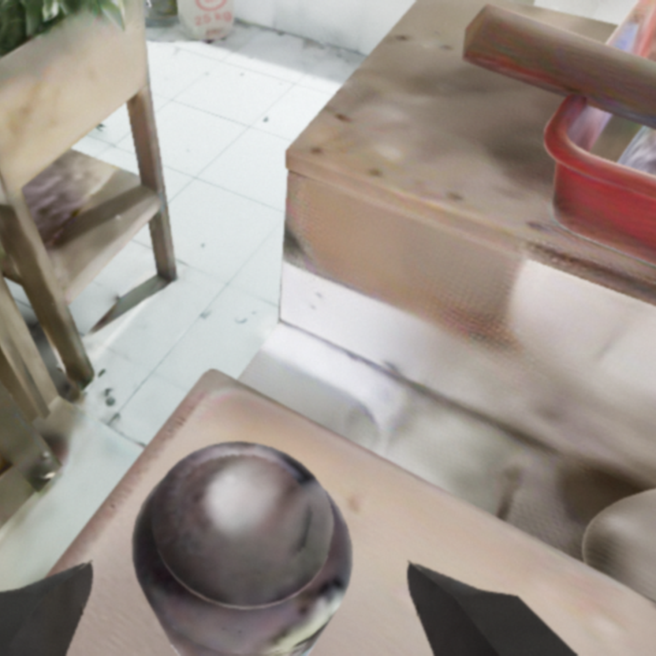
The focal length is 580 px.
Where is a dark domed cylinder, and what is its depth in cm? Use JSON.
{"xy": [276, 586], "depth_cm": 11.3}
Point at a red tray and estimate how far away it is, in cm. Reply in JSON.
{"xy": [584, 157], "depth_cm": 26.5}
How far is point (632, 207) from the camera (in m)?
0.274
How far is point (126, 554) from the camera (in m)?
0.199
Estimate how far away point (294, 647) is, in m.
0.129
